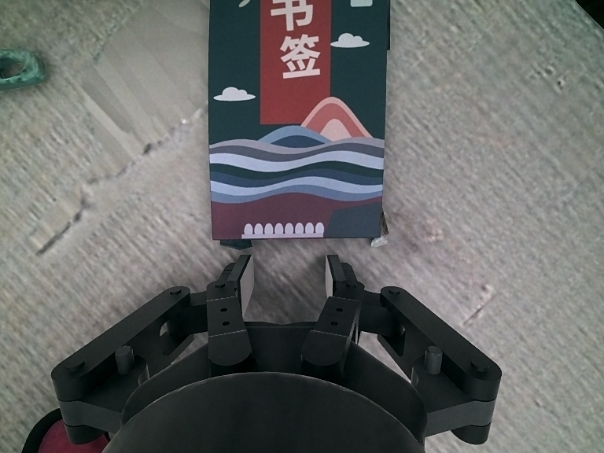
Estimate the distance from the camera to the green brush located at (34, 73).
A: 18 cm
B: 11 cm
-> A
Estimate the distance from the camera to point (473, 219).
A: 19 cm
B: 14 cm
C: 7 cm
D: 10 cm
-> A
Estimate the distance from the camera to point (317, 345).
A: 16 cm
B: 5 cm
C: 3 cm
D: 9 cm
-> D
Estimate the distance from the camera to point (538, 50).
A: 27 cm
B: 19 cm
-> B
